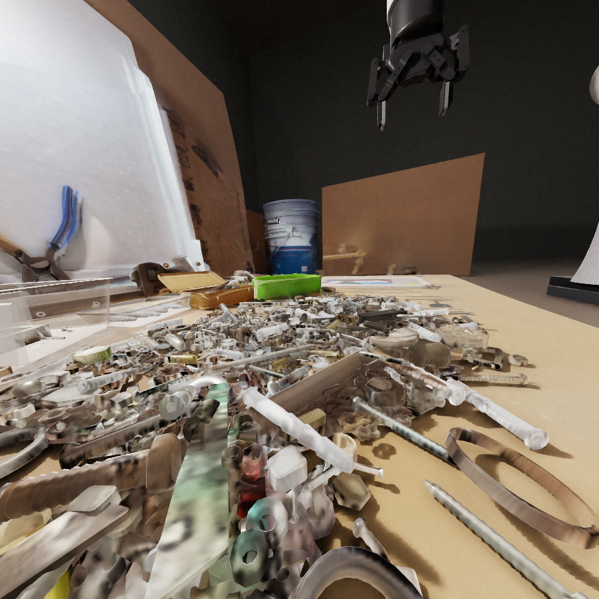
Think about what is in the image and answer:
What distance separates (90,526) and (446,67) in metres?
0.595

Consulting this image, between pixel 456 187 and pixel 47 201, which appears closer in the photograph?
pixel 47 201

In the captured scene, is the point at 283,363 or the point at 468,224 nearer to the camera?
the point at 283,363

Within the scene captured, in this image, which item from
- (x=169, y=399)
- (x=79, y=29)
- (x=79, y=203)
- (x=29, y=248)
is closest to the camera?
(x=169, y=399)

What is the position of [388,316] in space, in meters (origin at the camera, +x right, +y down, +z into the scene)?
(0.066, 0.016, 0.172)

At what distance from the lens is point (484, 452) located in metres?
0.074

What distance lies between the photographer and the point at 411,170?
0.901 metres

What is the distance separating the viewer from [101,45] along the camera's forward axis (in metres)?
0.492

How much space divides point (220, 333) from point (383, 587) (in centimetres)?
16.1

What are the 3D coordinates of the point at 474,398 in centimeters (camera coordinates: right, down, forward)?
(7.3, 4.3, 9.6)

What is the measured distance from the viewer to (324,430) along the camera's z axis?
3.19 inches

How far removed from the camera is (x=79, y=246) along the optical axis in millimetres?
381

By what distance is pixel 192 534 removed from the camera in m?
0.034

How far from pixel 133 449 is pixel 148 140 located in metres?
0.749

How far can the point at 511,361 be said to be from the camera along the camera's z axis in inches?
5.39

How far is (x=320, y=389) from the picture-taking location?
0.089m

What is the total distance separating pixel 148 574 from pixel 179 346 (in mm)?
125
